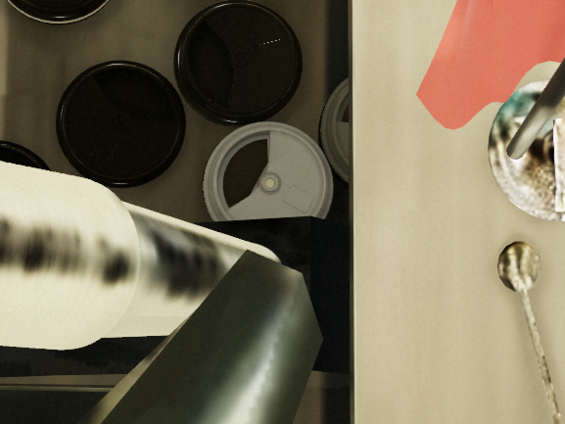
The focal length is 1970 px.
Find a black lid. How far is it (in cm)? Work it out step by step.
Position in the image: (105, 134)
Edge pixels: (56, 124), (185, 124)
Apparent span = 185 - 56 = 129 px
Real span ≈ 9.3 cm
Depth = focal length · real span / apparent span = 1970 · 9.3 / 129 = 142.0 cm
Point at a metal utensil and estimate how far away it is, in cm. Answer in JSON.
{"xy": [511, 269], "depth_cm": 111.2}
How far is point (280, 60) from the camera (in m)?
1.416
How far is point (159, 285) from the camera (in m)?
1.045
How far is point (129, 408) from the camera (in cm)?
89.4
